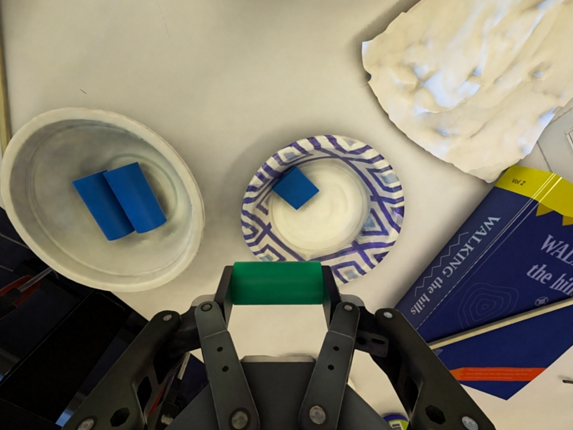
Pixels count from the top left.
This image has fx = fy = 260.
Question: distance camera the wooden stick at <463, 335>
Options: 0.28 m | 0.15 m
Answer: 0.28 m

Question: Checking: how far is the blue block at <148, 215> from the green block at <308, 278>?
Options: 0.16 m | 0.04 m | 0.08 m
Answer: 0.16 m

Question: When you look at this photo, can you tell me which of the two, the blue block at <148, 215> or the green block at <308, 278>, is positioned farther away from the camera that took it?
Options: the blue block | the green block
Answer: the blue block

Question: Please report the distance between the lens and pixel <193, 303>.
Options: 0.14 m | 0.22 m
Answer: 0.14 m

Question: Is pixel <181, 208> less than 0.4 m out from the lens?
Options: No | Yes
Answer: Yes

